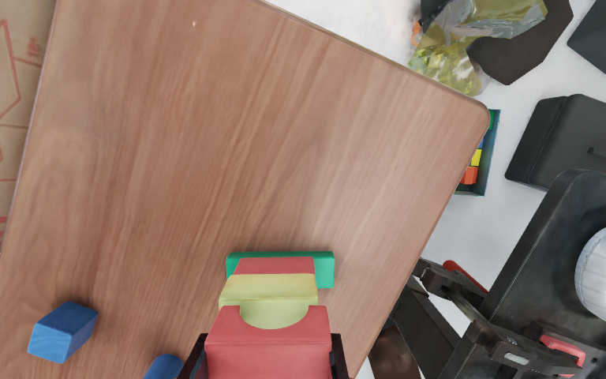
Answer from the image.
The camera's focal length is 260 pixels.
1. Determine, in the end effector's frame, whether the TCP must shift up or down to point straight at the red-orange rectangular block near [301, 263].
Up
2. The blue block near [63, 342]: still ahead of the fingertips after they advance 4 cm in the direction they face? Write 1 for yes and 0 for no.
1
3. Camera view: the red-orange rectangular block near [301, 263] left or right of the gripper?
Right
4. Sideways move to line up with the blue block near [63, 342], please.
17.4 cm to the left
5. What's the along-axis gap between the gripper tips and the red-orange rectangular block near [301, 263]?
Around 6.5 cm
